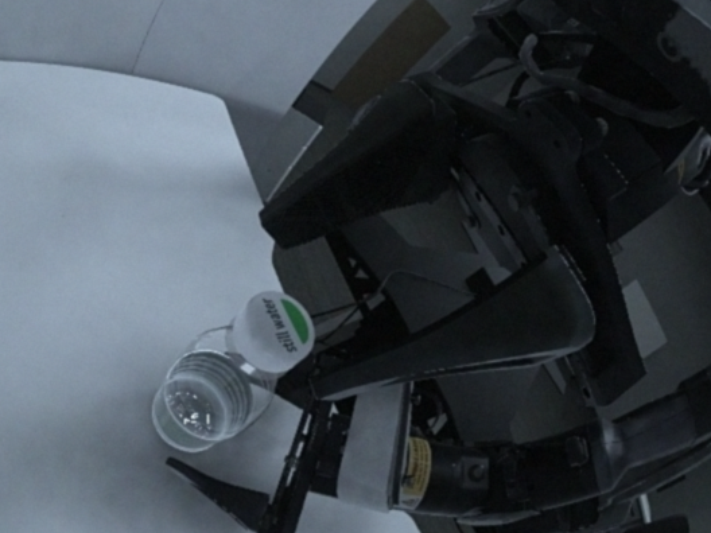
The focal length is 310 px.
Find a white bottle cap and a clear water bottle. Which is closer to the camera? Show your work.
White bottle cap: pixel (264, 338), depth: about 10.8 cm
Clear water bottle: pixel (195, 416), depth: about 13.3 cm
Compare the depths: 10.8 < 13.3
Answer: white bottle cap
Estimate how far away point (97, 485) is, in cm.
13.8
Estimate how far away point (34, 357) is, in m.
0.152
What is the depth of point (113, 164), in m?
0.302
